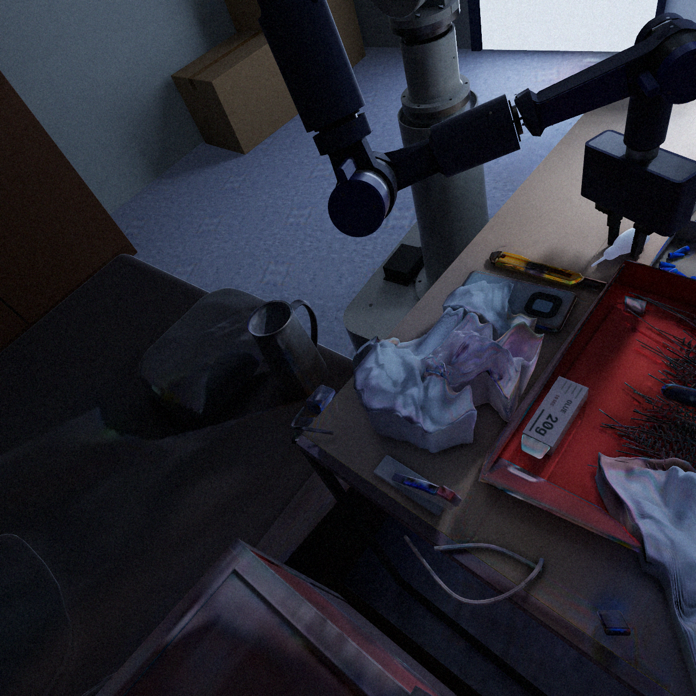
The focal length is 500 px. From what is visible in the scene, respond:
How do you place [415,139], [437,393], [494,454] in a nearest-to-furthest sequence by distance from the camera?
[494,454] < [437,393] < [415,139]

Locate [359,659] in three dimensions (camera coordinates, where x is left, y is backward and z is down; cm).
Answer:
(-0.9, -39.7, 24.5)

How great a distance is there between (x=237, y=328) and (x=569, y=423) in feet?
2.42

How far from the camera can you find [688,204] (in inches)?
24.95

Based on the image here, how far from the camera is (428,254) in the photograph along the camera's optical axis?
4.104 feet

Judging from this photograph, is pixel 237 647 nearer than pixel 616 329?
Yes

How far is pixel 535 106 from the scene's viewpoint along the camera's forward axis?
0.56 meters

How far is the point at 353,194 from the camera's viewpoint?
0.55 meters

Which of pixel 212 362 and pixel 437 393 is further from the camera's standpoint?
pixel 212 362

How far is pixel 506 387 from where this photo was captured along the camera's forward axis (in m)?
0.60

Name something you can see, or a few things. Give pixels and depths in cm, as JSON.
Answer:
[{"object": "mug", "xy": [299, 377], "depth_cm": 104.3}, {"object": "small glue carton", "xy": [535, 445], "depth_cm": 59.2}, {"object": "crumpled pinkish packet", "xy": [486, 375], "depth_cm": 61.8}]

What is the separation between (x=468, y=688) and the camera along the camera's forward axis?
717 mm

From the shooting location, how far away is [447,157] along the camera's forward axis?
60.0 cm

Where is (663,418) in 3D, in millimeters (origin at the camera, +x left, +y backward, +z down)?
(-371, -593, 83)

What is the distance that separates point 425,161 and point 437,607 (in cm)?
100.3

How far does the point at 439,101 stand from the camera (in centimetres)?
95.9

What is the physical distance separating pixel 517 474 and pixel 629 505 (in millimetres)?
115

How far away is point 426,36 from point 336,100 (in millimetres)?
469
